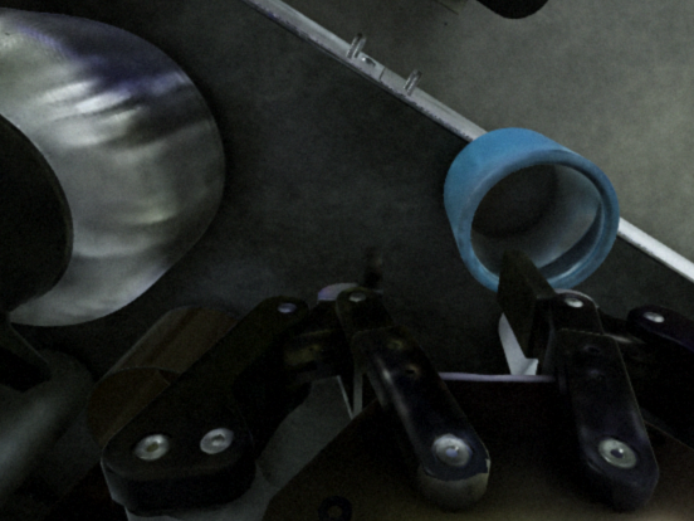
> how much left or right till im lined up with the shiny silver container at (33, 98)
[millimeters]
168 to the left
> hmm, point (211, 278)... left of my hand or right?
left
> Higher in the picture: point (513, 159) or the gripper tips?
point (513, 159)
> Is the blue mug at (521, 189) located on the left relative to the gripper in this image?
no
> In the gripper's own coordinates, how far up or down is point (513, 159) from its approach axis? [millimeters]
28 up
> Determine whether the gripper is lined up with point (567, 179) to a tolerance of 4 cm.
no
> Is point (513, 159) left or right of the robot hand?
right
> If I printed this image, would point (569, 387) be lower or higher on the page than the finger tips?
lower
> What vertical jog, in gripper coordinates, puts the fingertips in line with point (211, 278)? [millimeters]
85 down
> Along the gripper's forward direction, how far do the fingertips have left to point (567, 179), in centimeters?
11.8
